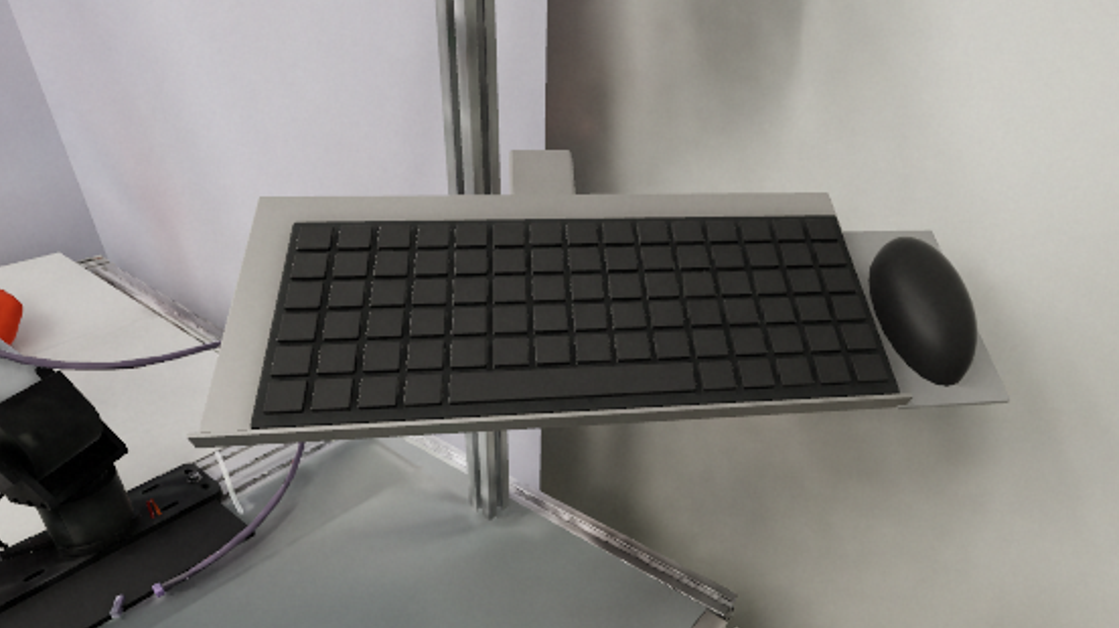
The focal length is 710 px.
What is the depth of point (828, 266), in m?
0.46
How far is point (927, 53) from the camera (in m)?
0.49
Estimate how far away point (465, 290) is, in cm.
41.5
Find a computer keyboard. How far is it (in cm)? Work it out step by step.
Pixel: (601, 323)
Opposite edges: (272, 326), (863, 293)
Size in the image = sqrt((863 - 272)^2 + (326 - 293)^2) = 592 px
Physical size ≈ 34.7 cm
Distance from the camera = focal length * physical size / size in the image = 710 * 34.7 / 592 = 41.6 cm
